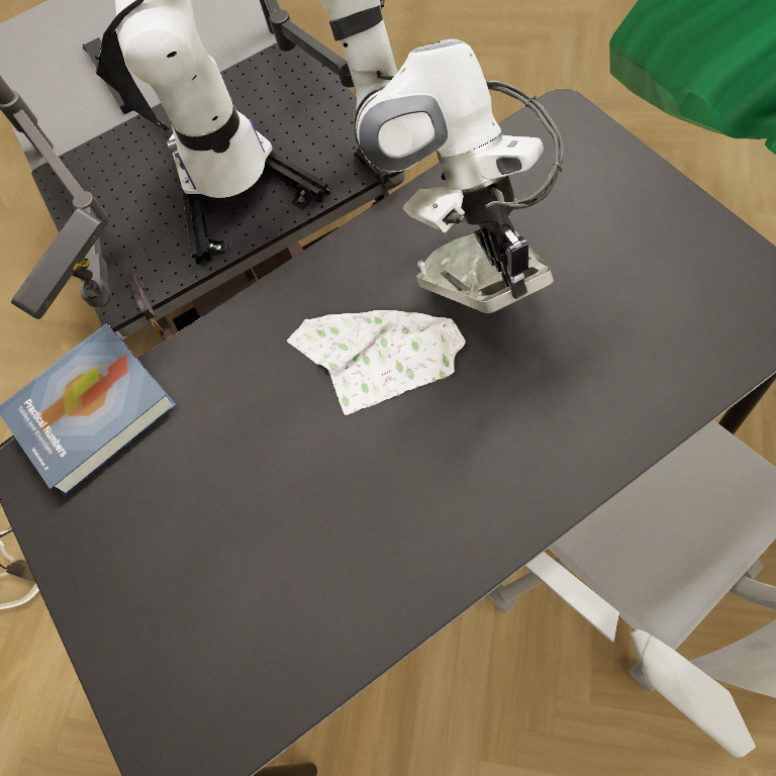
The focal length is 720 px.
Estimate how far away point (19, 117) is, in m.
1.433
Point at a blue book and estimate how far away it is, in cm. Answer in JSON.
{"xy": [50, 424], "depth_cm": 121.9}
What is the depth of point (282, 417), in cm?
121.3
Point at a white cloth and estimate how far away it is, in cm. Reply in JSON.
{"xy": [426, 351], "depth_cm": 121.4}
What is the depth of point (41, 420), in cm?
122.5
